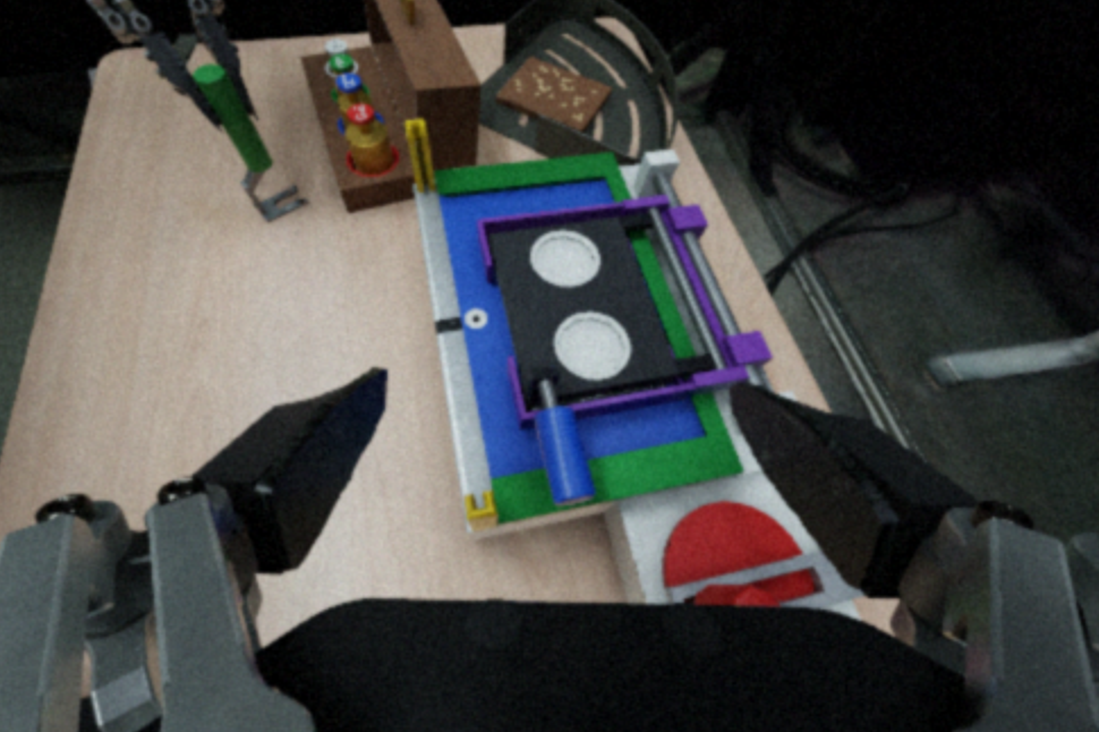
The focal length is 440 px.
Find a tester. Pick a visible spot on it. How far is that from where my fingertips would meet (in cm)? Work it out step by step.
Where the fingertips would meet: pixel (556, 372), depth ≈ 13.6 cm
Tester: pixel (612, 341), depth ≈ 27.7 cm
Ahead = object depth − fingertip depth = 27.7 − 13.6 = 14.1 cm
Right of the fingertips ≈ 4.8 cm
Down from the fingertips ≈ -2.4 cm
Straight-line distance = √(ahead² + right² + down²) = √(14.1² + 4.8² + (-2.4)²) = 15.1 cm
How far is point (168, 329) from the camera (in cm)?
34.6
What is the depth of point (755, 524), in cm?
25.9
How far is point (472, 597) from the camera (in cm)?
28.1
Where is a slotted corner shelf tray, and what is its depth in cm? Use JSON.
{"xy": [567, 16], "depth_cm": 53.8}
